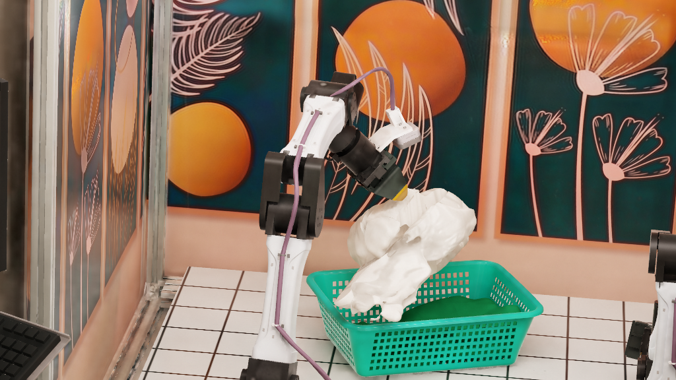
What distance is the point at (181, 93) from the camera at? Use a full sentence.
The point at (181, 93) appears at a camera distance of 4.81 meters.

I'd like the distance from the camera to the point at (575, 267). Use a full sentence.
Seen from the camera, the point at (575, 267) lies at a depth of 4.84 meters.

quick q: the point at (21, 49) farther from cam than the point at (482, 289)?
No

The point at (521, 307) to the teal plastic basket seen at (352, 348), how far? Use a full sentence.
Measured in 3D, the distance from the point at (521, 307) to the teal plastic basket seen at (352, 348) is 0.32 meters.

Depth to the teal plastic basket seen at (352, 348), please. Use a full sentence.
The estimated depth of the teal plastic basket seen at (352, 348) from the camera is 4.43 meters.

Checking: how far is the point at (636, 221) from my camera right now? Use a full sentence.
Judging by eye, the point at (636, 221) is 4.80 meters from the camera.

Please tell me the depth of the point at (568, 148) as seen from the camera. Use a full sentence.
Measured from the camera, the point at (568, 148) is 4.77 meters away.

